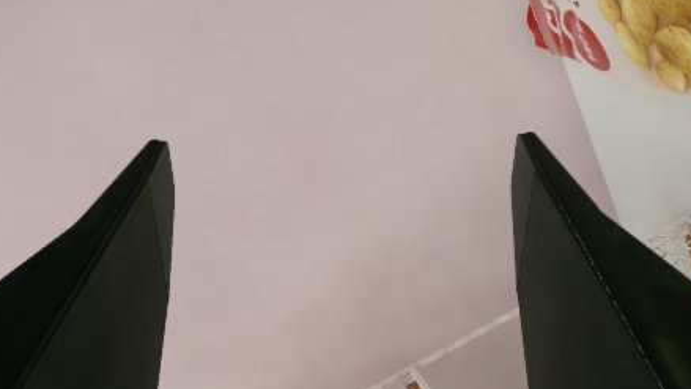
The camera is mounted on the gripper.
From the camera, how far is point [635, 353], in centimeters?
7.6 cm
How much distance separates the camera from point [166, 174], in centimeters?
11.9 cm
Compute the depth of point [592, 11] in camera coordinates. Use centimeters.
40.8 cm
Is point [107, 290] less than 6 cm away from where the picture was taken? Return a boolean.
false
